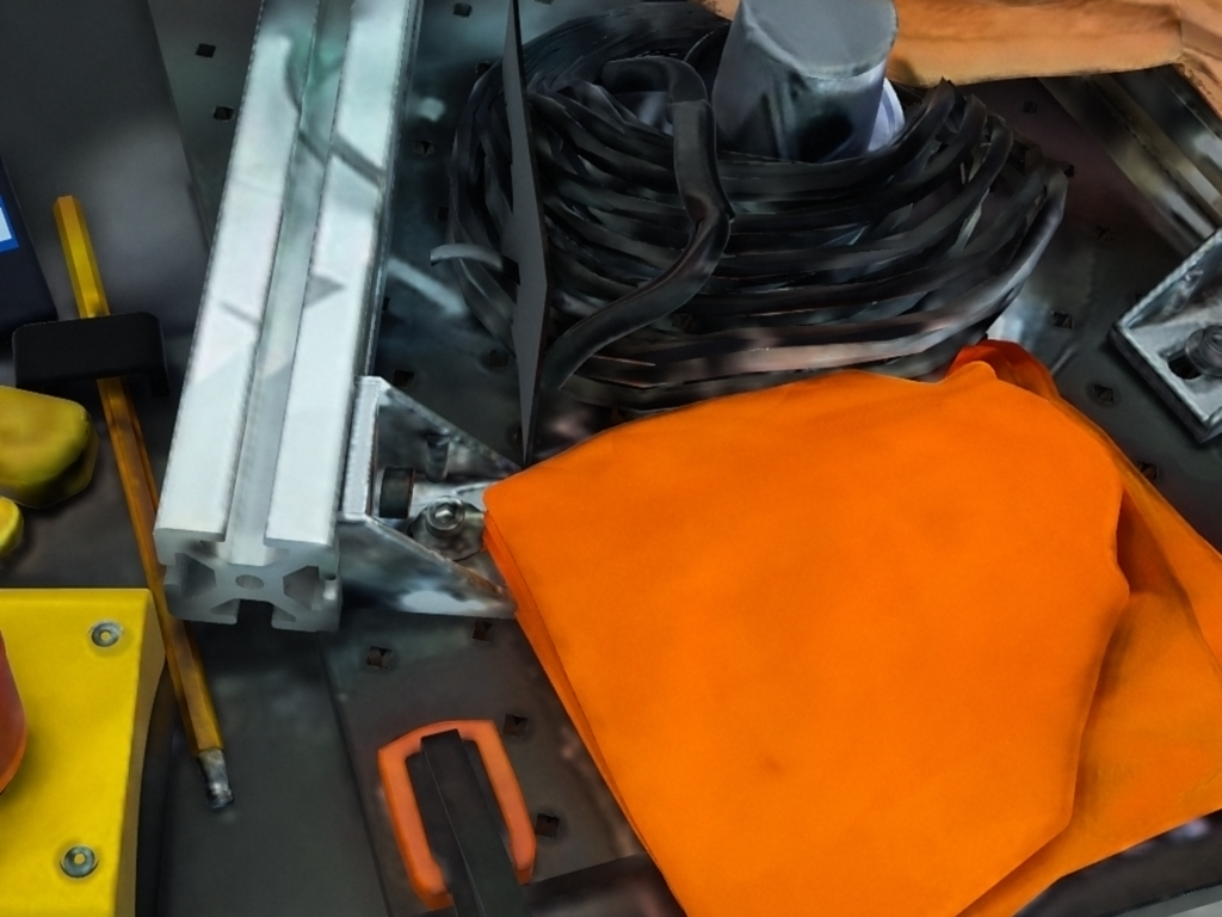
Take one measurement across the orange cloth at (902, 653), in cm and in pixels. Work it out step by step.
Actual size ~ 13.5 cm
Edges: (766, 389), (1030, 901)
Size in pixels = sqrt((1030 - 766)**2 + (901 - 389)**2) = 576 px
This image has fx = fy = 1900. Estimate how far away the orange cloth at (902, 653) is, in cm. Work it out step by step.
Depth = focal length * actual size / size in pixels = 1900 * 13.5 / 576 = 44.5 cm
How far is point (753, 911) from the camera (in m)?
0.405
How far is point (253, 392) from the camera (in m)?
0.443
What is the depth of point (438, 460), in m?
0.454
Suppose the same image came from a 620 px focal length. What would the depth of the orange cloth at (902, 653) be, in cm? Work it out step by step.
Depth = focal length * actual size / size in pixels = 620 * 13.5 / 576 = 14.5 cm
